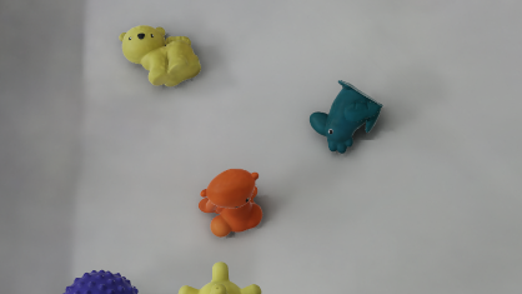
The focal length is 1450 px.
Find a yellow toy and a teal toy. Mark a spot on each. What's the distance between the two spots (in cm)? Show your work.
Yellow toy: at (159, 56), depth ≈ 164.4 cm
Teal toy: at (349, 110), depth ≈ 158.6 cm
Difference in the image plane ≈ 22.2 cm
Depth difference = 164.4 - 158.6 = 5.8 cm
Straight-line distance = √(difference in the image plane² + depth difference²) = √(22.2² + 5.8²) = 22.9 cm
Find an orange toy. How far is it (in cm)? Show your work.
Location: (241, 192)
Edges: (198, 205), (253, 200)
Size in the image = √((253 - 198)² + (205 - 200)²) = 55 px
Actual size ≈ 5.9 cm
Distance = focal length × actual size / size in the image = 1450 × 5.9 / 55 = 155.5 cm
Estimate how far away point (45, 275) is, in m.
1.528
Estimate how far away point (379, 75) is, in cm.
167.0
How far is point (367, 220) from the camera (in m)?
1.568
